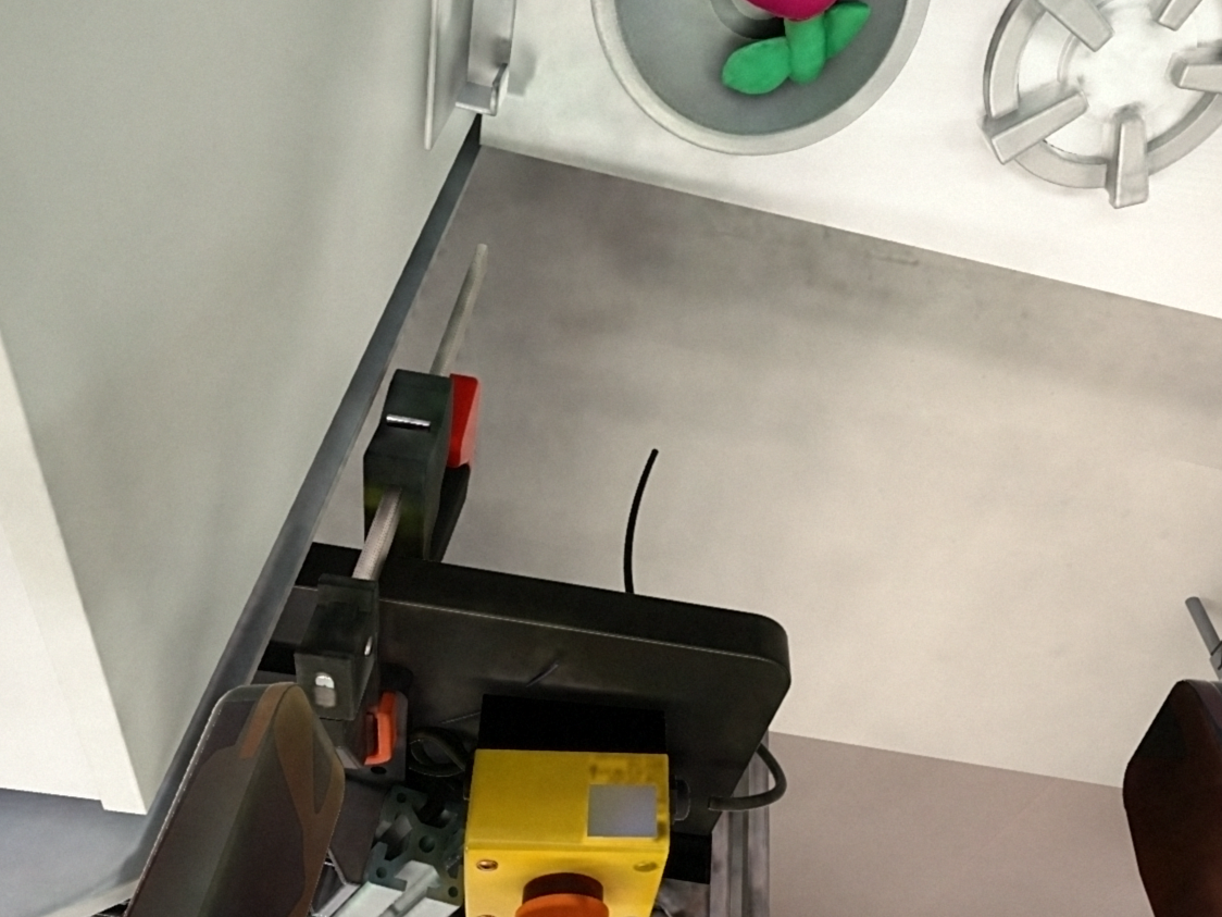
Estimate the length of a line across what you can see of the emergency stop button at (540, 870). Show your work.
Actual size ≈ 7.2 cm
Edge pixels: (464, 863), (659, 881)
Size in pixels = sqrt((659 - 464)^2 + (881 - 863)^2) = 196 px
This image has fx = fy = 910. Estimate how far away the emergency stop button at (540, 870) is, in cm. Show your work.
Distance = focal length * actual size / size in pixels = 910 * 7.2 / 196 = 33.4 cm
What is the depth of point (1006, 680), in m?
1.560
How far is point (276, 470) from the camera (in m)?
0.242
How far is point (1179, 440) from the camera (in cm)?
120.2
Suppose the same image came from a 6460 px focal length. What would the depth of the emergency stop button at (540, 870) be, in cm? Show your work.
Distance = focal length * actual size / size in pixels = 6460 * 7.2 / 196 = 237.3 cm
